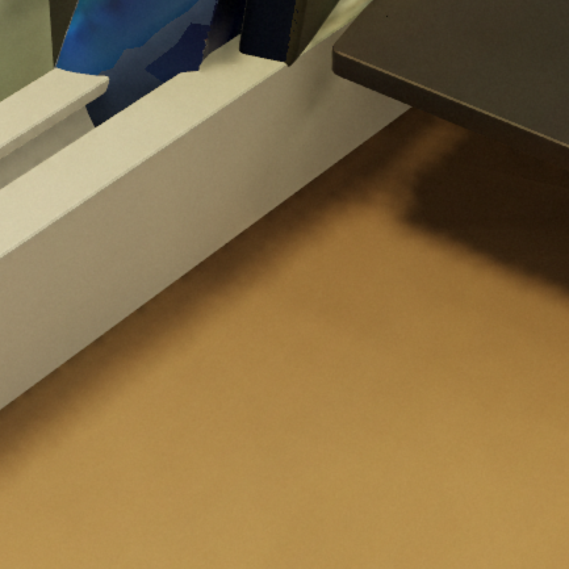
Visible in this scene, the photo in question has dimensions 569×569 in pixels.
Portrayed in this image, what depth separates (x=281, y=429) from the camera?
249 mm

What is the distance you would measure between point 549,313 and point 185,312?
0.042 metres

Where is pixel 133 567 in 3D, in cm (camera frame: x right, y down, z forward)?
(-1.5, 2.9, 23.2)

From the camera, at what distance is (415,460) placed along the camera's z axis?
0.245 metres

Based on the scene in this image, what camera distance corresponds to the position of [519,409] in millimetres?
252

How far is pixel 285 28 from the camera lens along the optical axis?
0.887 ft

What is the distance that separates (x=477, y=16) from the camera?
27.3 cm

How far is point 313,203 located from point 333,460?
0.158ft

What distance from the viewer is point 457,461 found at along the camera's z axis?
0.245 meters

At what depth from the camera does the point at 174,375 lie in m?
0.257

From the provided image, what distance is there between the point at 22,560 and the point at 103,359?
0.033 m

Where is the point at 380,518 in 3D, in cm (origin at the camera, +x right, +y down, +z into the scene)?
(1.0, 2.4, 23.8)

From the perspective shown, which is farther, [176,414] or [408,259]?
[408,259]

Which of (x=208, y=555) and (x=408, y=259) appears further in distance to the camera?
(x=408, y=259)

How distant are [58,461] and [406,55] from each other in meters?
0.064

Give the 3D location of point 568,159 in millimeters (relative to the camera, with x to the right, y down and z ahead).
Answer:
(31, -14, 252)

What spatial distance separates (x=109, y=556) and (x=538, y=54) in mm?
80

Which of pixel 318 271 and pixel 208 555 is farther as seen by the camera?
pixel 318 271

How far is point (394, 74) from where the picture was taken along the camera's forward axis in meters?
0.263

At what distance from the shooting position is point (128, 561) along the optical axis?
9.17 inches

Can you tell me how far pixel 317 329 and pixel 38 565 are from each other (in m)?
0.048
